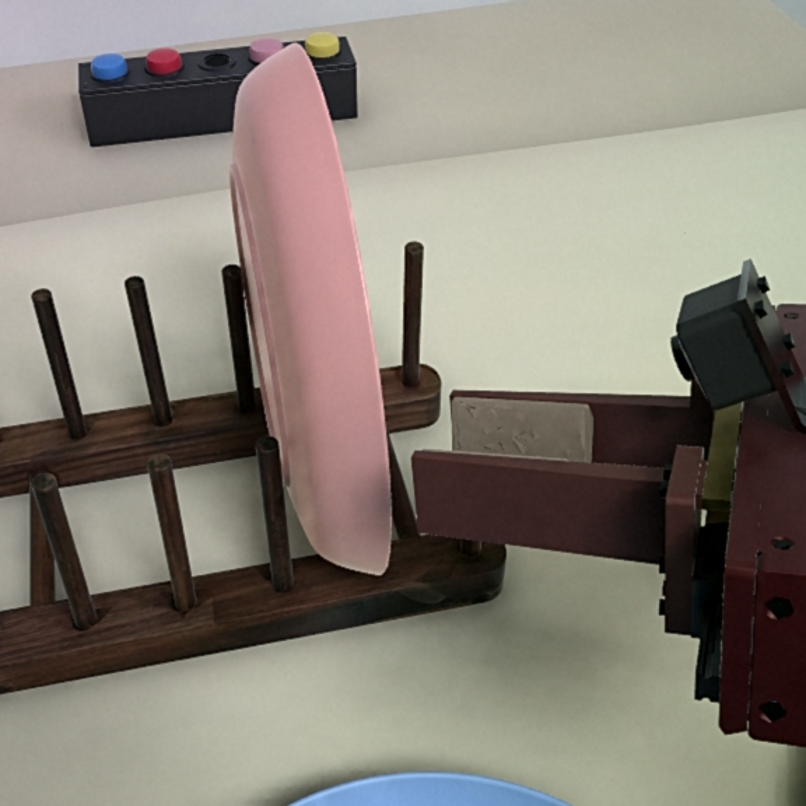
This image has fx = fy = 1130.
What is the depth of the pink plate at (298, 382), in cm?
36.9
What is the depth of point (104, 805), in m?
0.397
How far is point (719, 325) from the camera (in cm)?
25.9
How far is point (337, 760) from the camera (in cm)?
40.8
